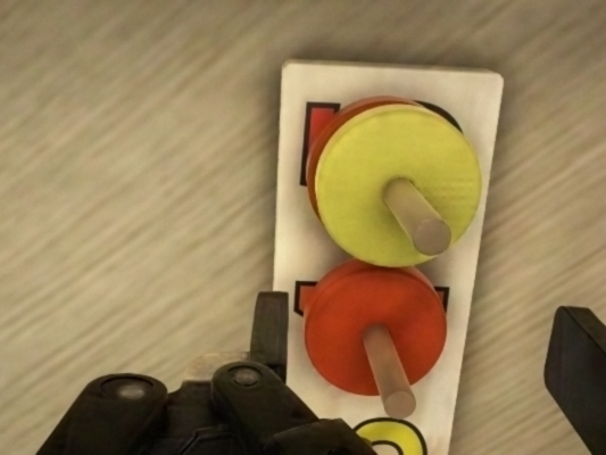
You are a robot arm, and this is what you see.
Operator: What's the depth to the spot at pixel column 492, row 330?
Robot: Depth: 0.199m.
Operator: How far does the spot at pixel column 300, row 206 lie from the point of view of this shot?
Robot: Looks like 0.172m.
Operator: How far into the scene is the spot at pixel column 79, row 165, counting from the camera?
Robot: The depth is 0.180m.
